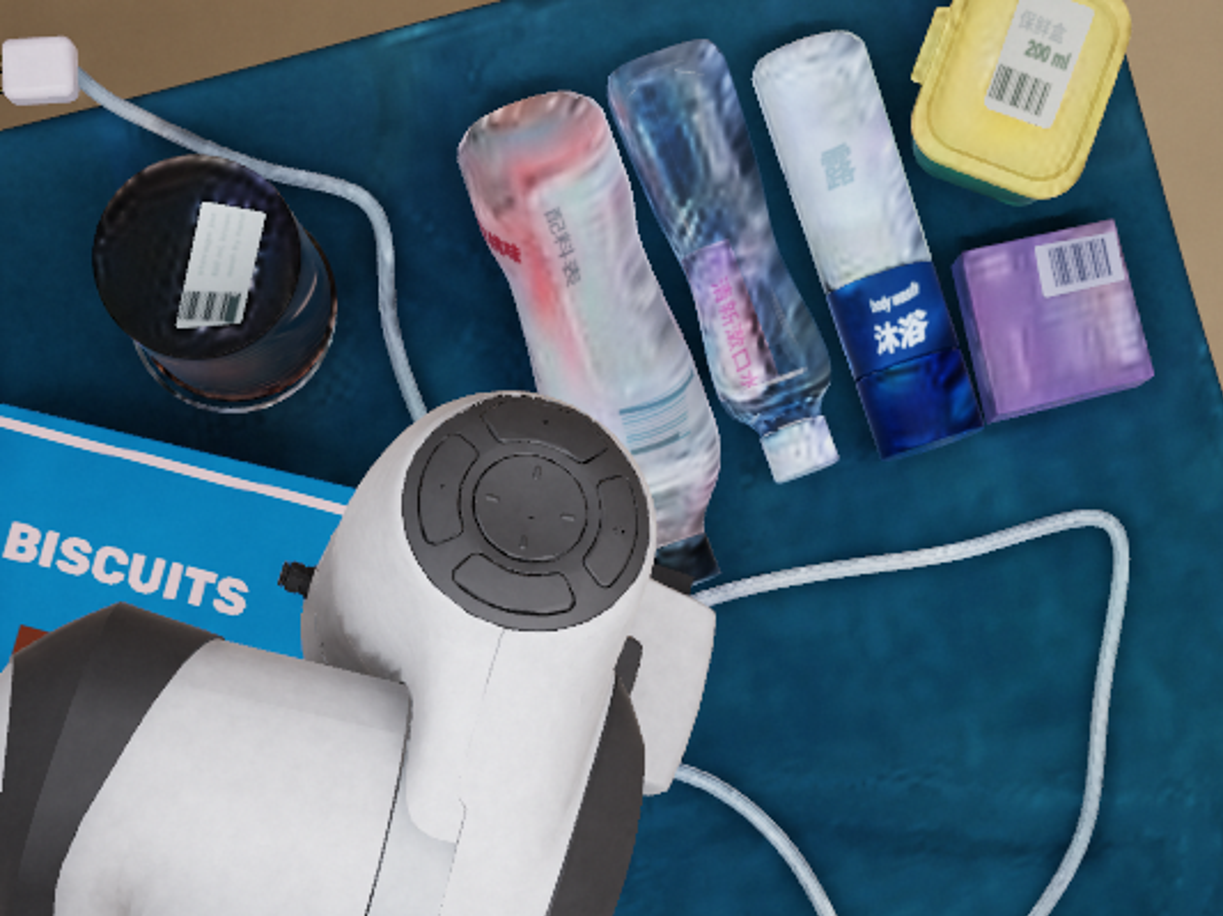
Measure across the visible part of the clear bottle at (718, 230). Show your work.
Physical size ≈ 16.6 cm
Edges: (656, 50), (787, 426)
Size in the image = √((787 − 656)² + (426 − 50)²) = 398 px
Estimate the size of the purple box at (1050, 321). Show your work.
Physical size ≈ 7.2 cm
Edges: (1029, 236), (1071, 403)
Size in the image = √((1071 − 1029)² + (403 − 236)²) = 172 px
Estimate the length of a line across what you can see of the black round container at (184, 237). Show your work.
Physical size ≈ 8.0 cm
Edges: (133, 339), (300, 224)
Size in the image = √((300 − 133)² + (339 − 224)²) = 203 px
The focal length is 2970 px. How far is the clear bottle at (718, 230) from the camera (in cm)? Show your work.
Distance from the camera = focal length × physical size ÷ size in the image = 2970 × 16.6 ÷ 398 = 123.9 cm
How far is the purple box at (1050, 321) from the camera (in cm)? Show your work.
Distance from the camera = focal length × physical size ÷ size in the image = 2970 × 7.2 ÷ 172 = 124.3 cm
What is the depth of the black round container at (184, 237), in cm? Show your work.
Distance from the camera = focal length × physical size ÷ size in the image = 2970 × 8.0 ÷ 203 = 117.0 cm
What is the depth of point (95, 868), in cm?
77.5
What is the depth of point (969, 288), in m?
1.248
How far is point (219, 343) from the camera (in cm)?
117.1
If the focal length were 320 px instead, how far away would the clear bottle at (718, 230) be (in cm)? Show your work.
Distance from the camera = focal length × physical size ÷ size in the image = 320 × 16.6 ÷ 398 = 13.3 cm
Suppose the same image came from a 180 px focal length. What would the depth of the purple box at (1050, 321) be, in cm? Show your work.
Distance from the camera = focal length × physical size ÷ size in the image = 180 × 7.2 ÷ 172 = 7.5 cm
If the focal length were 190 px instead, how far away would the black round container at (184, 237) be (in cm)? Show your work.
Distance from the camera = focal length × physical size ÷ size in the image = 190 × 8.0 ÷ 203 = 7.5 cm
